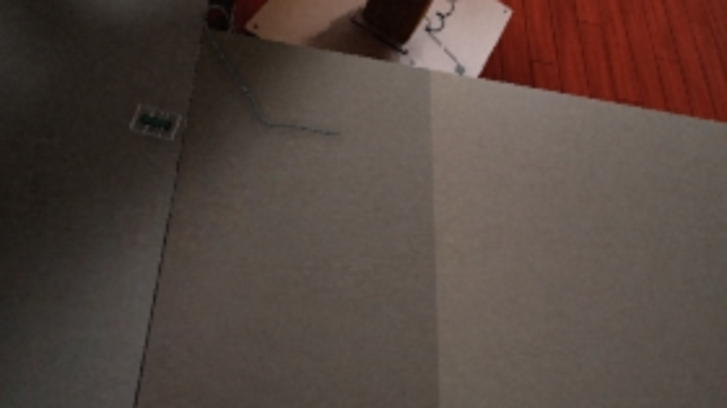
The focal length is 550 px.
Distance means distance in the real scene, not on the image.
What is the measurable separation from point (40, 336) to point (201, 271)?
185 millimetres

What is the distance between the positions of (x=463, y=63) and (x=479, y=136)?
58.7cm

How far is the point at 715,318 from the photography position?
3.009ft

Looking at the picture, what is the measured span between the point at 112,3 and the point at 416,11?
0.691m

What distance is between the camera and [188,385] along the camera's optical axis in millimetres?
707

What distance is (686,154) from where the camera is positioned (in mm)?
1031

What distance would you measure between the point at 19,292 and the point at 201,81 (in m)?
0.360

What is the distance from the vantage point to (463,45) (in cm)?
146.6

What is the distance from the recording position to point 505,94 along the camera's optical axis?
0.972 metres

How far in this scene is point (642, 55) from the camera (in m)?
2.000

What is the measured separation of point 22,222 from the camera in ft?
2.375

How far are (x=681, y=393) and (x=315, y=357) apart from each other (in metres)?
0.587

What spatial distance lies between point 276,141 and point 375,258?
231 millimetres

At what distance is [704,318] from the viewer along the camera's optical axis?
91.2 cm

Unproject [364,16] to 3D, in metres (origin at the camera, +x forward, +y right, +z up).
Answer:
(1.387, 0.017, 0.495)

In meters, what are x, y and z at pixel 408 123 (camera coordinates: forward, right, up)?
(0.903, 0.085, 0.140)

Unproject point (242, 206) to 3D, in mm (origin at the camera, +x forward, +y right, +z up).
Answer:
(794, -161, 2)

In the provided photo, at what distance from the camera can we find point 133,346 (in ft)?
2.319
